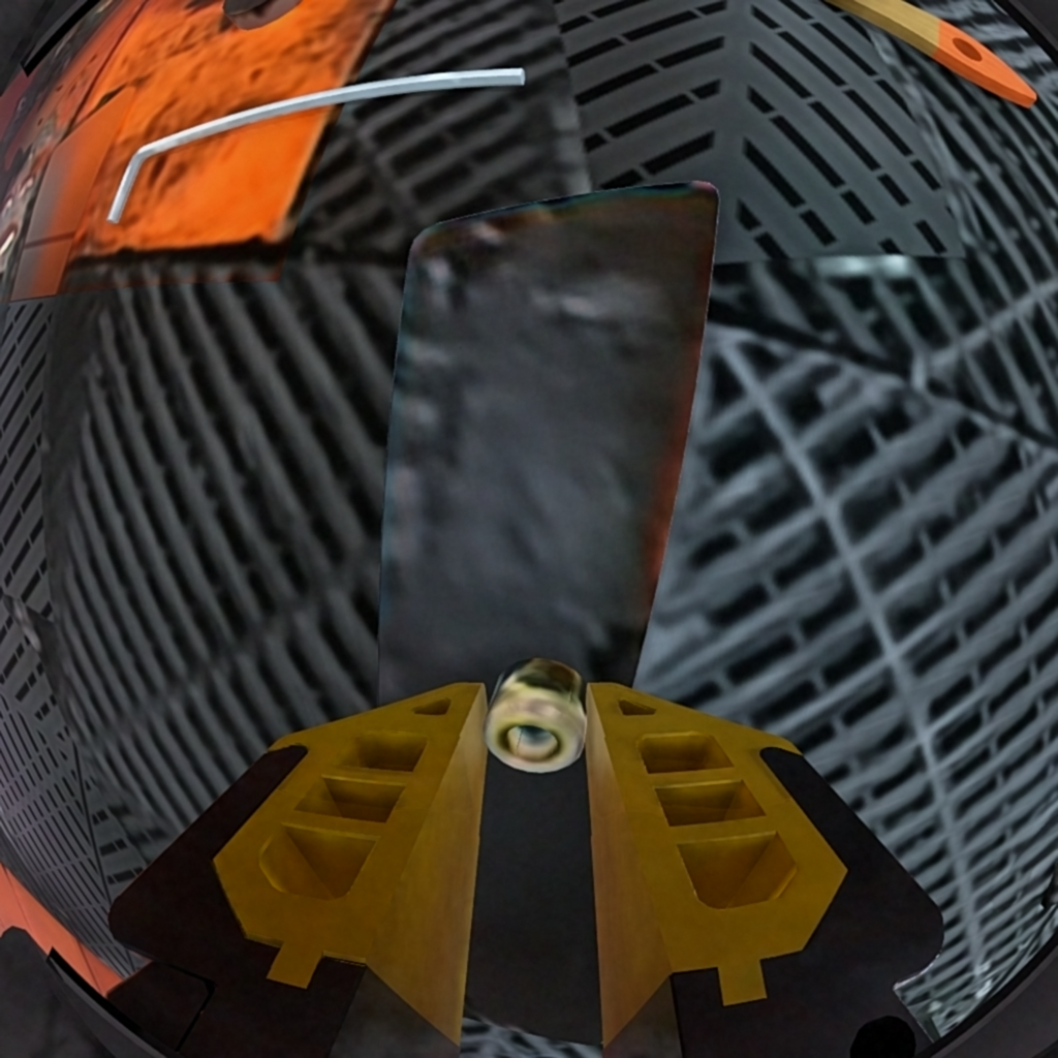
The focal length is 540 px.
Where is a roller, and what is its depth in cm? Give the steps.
Position in the image: (517, 734)
Edge pixels: (490, 701), (585, 728)
Apparent span = √((585 − 490)² + (728 − 701)²) = 99 px
Real span ≈ 1.7 cm
Distance = focal length × real span ÷ apparent span = 540 × 1.7 ÷ 99 = 9.3 cm
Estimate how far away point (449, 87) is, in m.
0.115
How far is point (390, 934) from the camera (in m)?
0.037
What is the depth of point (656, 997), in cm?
3.2
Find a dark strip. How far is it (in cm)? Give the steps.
Position in the image: (512, 364)
Edge pixels: (388, 427), (683, 460)
Apparent span = √((683 − 388)² + (460 − 427)²) = 297 px
Real span ≈ 6.4 cm
Distance = focal length × real span ÷ apparent span = 540 × 6.4 ÷ 297 = 11.6 cm
